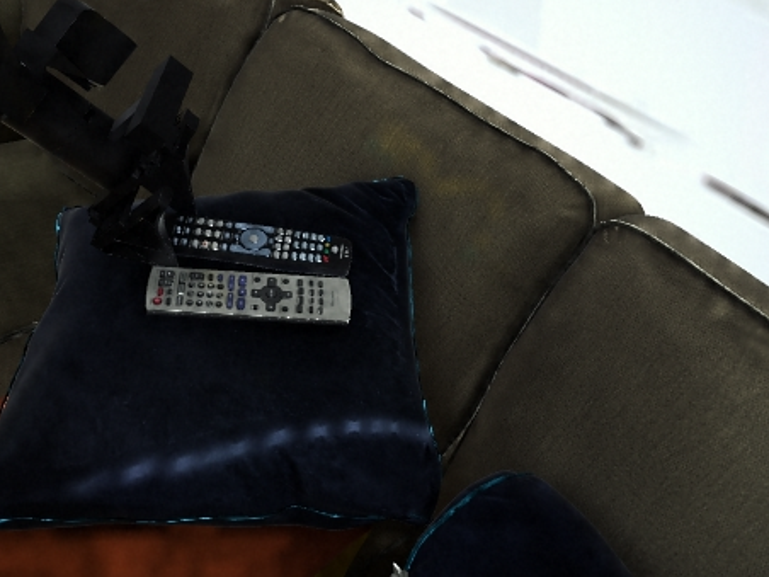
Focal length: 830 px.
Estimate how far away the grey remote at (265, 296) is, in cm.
77.7
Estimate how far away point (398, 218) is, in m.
0.952
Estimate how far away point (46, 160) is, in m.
1.548
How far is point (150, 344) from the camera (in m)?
0.755
